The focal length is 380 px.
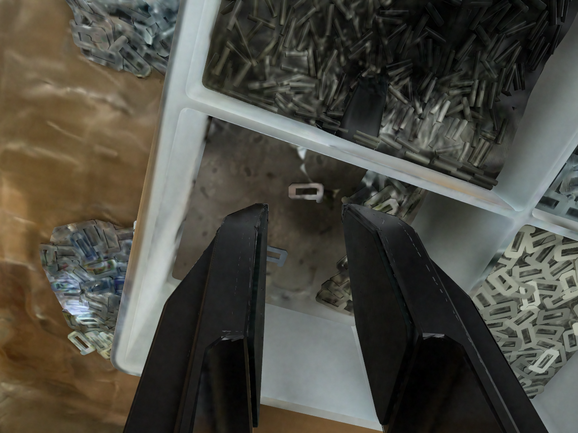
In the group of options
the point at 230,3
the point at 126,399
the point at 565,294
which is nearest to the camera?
the point at 230,3

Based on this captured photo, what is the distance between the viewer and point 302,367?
12.7 centimetres

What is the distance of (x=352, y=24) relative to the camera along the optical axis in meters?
0.086

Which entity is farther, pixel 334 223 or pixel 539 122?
pixel 334 223

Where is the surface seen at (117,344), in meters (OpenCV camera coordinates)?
(-0.047, 0.035, 0.103)

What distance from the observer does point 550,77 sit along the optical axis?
0.091m

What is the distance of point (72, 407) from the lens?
0.574ft

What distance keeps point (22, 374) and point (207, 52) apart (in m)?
0.165

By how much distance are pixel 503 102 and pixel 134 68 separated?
100mm

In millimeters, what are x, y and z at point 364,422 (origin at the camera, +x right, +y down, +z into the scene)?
(24, 64, 118)

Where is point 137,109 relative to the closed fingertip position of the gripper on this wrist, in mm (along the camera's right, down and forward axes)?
(-51, -32, 14)

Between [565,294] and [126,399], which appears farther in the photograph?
[126,399]

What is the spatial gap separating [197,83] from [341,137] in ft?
0.114

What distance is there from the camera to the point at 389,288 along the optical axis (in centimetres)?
6.3

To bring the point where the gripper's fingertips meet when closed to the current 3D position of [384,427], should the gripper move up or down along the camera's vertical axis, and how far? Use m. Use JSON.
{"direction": "down", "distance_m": 0.040}

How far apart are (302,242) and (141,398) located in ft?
0.296

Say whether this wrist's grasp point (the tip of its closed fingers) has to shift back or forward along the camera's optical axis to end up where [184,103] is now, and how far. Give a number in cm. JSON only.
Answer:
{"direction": "back", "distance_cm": 2.7}

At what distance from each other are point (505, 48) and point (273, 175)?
7.1 cm

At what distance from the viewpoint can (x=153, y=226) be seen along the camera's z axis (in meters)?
0.088

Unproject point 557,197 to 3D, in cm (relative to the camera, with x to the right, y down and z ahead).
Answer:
(6.7, -0.5, 9.6)

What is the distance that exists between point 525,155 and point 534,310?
0.224ft

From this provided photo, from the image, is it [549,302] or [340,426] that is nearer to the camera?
[549,302]

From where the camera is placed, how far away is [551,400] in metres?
0.147

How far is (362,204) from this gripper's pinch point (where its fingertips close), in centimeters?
3.1

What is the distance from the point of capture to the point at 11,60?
0.365 feet

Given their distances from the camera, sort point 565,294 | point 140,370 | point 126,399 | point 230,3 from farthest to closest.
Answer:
point 126,399, point 565,294, point 140,370, point 230,3

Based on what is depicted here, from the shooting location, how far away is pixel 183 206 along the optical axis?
123mm
